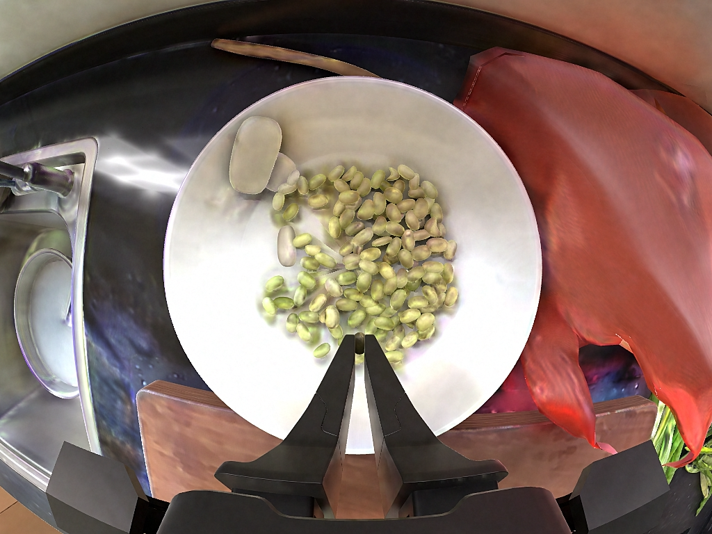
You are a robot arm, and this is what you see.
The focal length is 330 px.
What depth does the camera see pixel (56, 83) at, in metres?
about 0.20 metres
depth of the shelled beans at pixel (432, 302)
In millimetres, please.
about 181 millimetres
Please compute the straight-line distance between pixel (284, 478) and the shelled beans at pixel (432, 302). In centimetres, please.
about 13 centimetres
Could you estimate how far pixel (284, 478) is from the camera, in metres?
about 0.06 metres
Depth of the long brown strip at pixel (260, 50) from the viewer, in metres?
about 0.19 metres
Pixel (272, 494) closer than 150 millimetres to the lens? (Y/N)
Y
